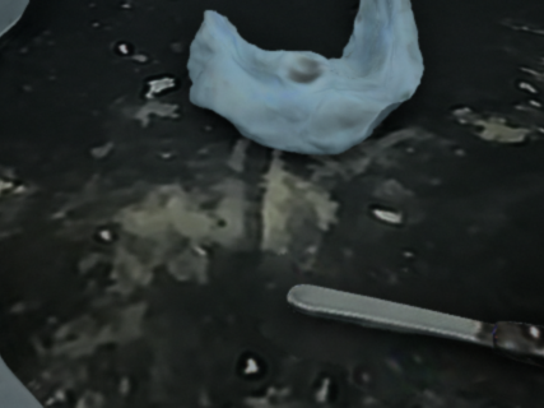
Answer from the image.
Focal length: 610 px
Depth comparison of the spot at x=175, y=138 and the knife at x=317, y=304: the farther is the spot at x=175, y=138.
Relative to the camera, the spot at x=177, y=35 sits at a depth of 9 inches.
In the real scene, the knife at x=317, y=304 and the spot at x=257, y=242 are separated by 1 inch, point to point.
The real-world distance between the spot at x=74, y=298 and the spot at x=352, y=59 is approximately 5 inches.
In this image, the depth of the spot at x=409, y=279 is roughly 7 inches.
